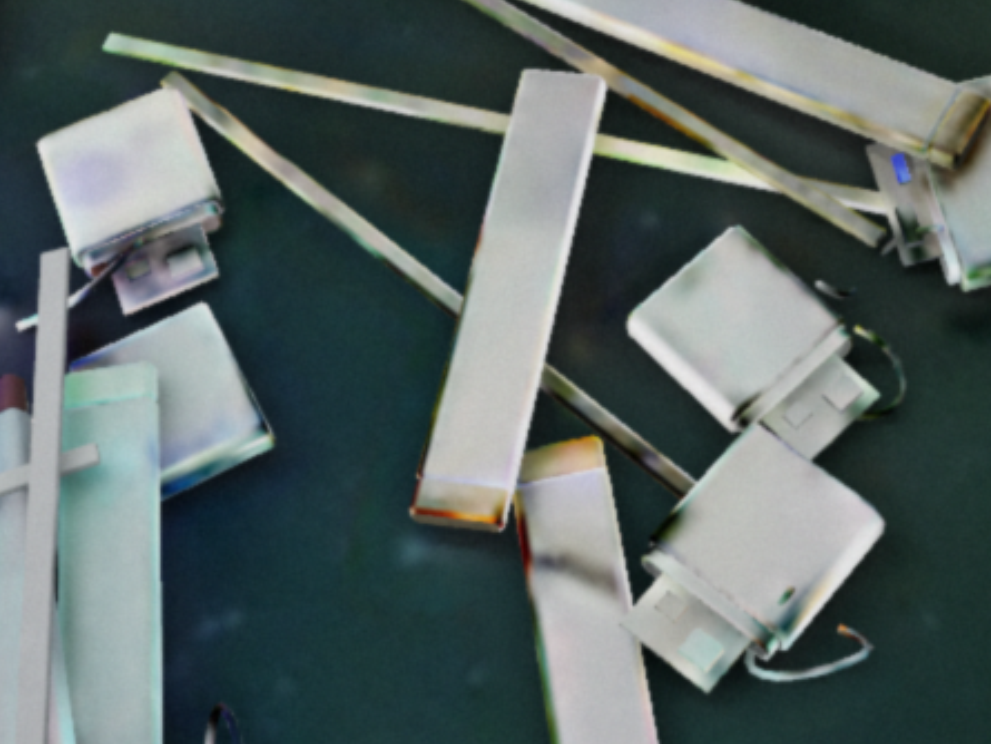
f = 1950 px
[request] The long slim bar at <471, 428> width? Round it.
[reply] 1in
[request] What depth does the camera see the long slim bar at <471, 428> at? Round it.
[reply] 19in
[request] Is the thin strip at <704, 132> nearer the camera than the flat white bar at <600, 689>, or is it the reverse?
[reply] The flat white bar
